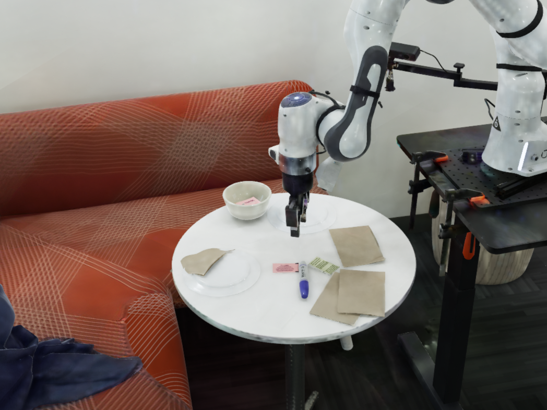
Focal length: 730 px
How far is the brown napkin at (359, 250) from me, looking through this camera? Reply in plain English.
Close to 1.84 meters.

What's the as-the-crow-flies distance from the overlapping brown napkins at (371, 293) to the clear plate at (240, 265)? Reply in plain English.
I get 0.33 meters.

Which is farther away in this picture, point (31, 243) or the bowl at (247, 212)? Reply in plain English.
Point (31, 243) is further.

